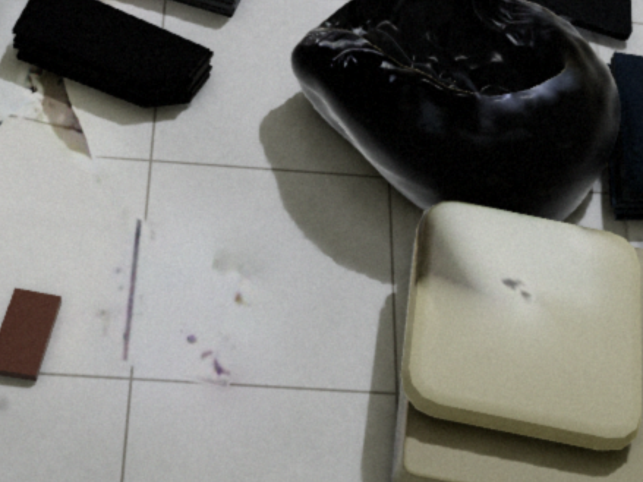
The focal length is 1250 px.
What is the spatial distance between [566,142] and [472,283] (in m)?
0.219

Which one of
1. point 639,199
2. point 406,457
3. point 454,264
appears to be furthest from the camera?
point 639,199

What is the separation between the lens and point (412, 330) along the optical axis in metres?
1.347

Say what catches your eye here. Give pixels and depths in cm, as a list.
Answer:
- black plastic bag (511, 113): 143.7 cm
- cream rounded-square block (491, 295): 137.6 cm

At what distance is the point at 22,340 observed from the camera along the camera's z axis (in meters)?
1.386

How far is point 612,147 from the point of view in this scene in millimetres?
1560

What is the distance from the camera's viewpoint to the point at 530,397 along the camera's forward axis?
1.314 metres

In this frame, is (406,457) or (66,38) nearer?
(406,457)

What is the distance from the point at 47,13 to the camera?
1.589 meters

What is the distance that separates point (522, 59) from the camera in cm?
159.3

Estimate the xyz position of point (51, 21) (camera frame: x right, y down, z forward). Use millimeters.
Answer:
(-344, -280, 1584)

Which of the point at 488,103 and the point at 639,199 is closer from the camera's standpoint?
the point at 488,103

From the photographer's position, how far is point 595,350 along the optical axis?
135.5 cm

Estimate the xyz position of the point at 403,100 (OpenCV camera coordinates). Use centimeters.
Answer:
(9.4, -16.1, 143.3)

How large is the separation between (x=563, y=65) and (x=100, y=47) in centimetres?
57.8

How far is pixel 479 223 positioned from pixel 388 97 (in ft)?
0.586

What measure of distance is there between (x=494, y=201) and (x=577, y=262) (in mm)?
132

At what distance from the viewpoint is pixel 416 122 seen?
1431mm
